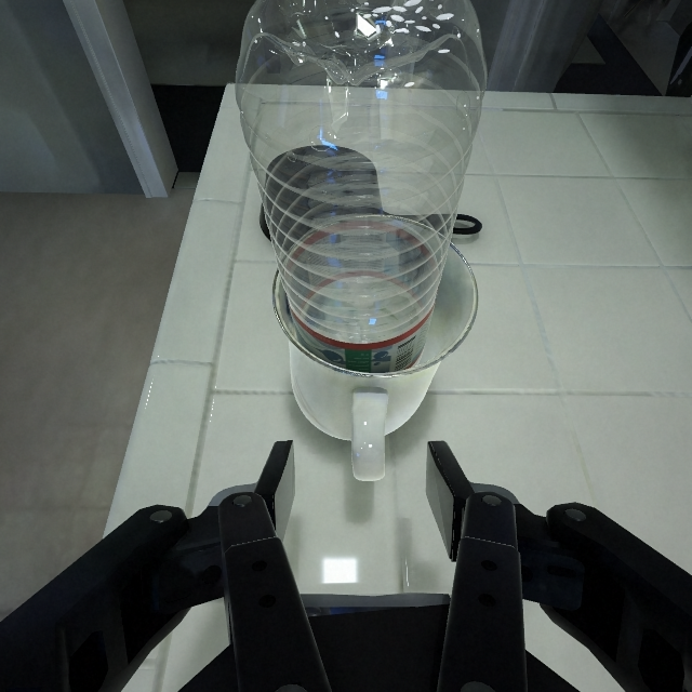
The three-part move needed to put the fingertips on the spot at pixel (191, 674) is 0.07 meters to the left, 0.11 meters down and 0.01 meters forward.
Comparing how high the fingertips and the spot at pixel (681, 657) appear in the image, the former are higher.
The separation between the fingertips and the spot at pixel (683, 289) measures 0.31 meters.
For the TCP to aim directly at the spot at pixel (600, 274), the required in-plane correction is 0.19 meters to the right and 0.06 meters up.
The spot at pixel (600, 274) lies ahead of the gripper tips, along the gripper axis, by 0.19 meters.
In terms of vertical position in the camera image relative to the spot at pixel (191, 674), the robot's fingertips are further up.
